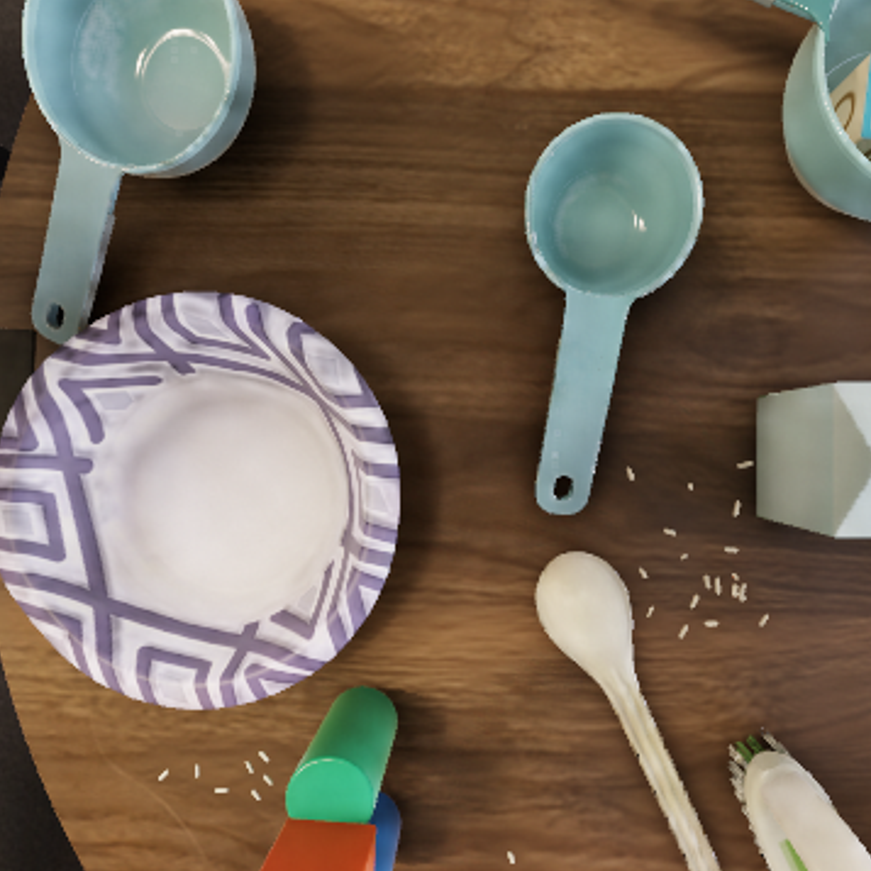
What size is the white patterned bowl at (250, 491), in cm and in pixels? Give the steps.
Real size ≈ 14.8 cm
Opposite edges: (52, 353), (343, 645)
Size in the image = √((343 - 52)² + (645 - 353)²) = 412 px
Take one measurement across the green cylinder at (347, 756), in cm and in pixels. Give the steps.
Real size ≈ 2.8 cm
Opposite edges: (310, 746), (385, 767)
Size in the image = √((385 - 310)² + (767 - 746)²) = 78 px
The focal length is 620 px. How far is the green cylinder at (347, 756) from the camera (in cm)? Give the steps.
Depth = focal length × real size / size in the image = 620 × 2.8 / 78 = 22.3 cm
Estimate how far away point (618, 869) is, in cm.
25.9
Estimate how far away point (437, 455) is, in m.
0.258
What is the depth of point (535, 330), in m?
0.255
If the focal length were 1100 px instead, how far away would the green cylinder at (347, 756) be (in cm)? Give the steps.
Depth = focal length × real size / size in the image = 1100 × 2.8 / 78 = 39.5 cm
